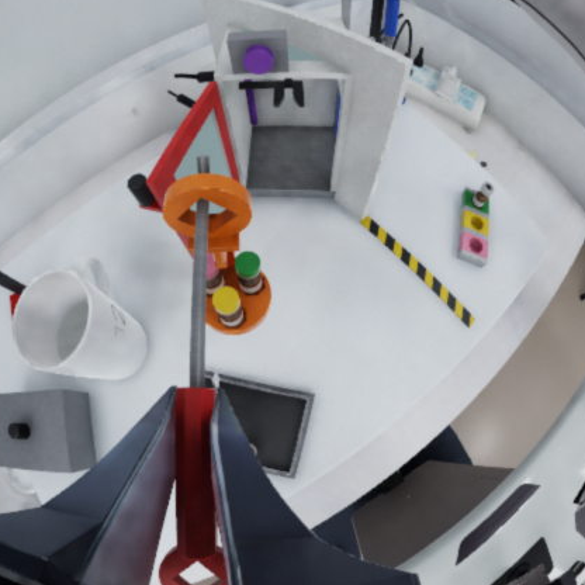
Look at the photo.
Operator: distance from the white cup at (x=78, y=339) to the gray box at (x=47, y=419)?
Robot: 9.2 cm
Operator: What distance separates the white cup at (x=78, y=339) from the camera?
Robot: 25.6 cm
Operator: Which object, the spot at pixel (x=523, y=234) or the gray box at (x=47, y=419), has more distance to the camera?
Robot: the spot at pixel (x=523, y=234)
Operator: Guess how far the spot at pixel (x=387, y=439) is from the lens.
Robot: 34.5 cm
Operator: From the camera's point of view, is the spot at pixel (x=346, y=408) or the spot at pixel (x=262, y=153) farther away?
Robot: the spot at pixel (x=262, y=153)
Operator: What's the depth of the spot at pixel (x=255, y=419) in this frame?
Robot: 29.1 cm
